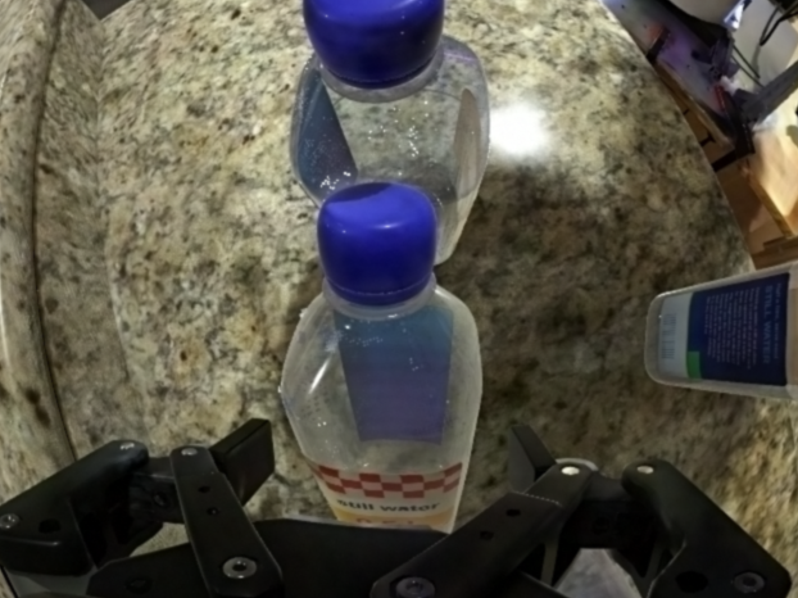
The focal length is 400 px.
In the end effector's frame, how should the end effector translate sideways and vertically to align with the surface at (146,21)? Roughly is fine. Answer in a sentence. The in-plane displacement from the gripper axis to the surface at (146,21) amounts to 0.27 m left and 0.32 m up.
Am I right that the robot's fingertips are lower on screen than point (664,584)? No.
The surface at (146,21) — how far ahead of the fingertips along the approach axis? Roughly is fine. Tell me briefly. About 0.12 m, forward only.
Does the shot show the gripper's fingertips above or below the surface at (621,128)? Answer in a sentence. The gripper's fingertips appear below the surface at (621,128) in the shot.
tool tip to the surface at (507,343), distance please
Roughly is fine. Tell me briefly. Looks like 0.11 m.
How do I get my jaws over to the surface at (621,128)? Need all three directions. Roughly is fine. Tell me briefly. Should be 0.16 m right, 0.17 m up and 0.11 m forward.
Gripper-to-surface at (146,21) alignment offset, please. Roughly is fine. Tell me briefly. About 0.27 m left and 0.32 m up.
